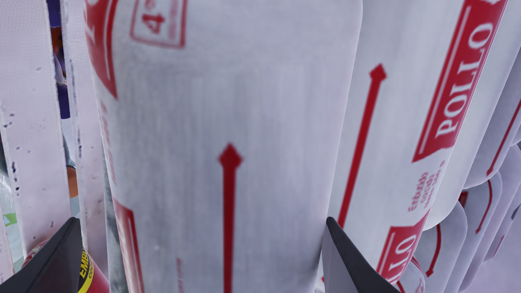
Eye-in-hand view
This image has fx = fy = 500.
Q: Robot, how far are your fingertips from point <82, 285>?
(A) 329 mm
(B) 155 mm
(C) 34 mm
(D) 73 mm
A: A
Q: Is the gripper going to be short of point <376, 231> even after moving 25 mm in the direction it points?
(A) Yes
(B) No
A: A
Q: Point <376, 231> — left of the gripper or not?
(A) Yes
(B) No
A: B
